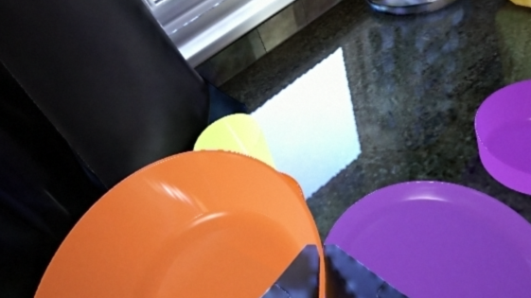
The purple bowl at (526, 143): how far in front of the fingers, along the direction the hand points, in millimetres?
I'd say 201 mm.
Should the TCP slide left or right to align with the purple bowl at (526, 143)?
Should be right.
